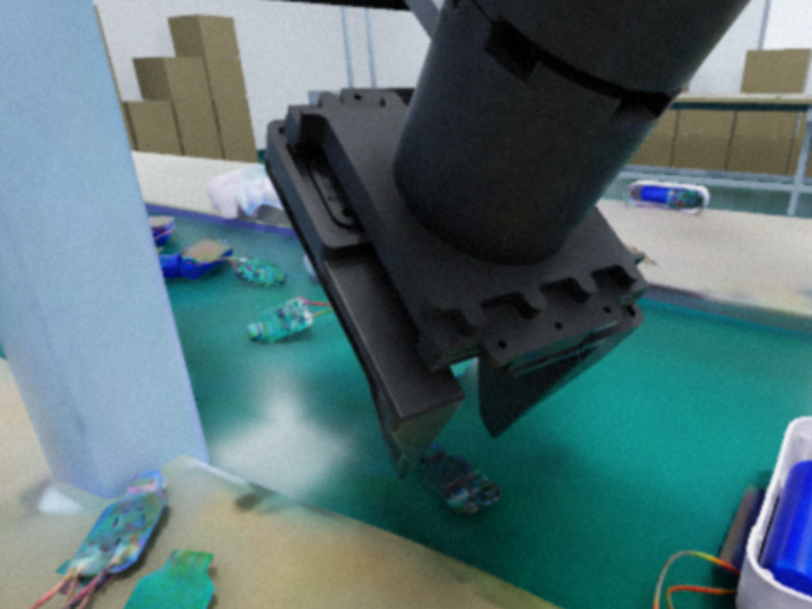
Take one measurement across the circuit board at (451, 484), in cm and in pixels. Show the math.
True span ~ 1.8 cm
Endpoints: (440, 496), (471, 465)
Span in pixels = sqrt((471 - 440)**2 + (496 - 465)**2) = 44 px
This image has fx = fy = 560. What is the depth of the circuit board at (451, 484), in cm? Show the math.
Depth = focal length * true span / span in pixels = 560 * 1.8 / 44 = 22.9 cm
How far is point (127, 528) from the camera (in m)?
0.181
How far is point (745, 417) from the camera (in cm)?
26.8
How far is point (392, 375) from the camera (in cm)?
14.7
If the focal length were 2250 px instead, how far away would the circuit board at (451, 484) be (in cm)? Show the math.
Depth = focal length * true span / span in pixels = 2250 * 1.8 / 44 = 92.0 cm
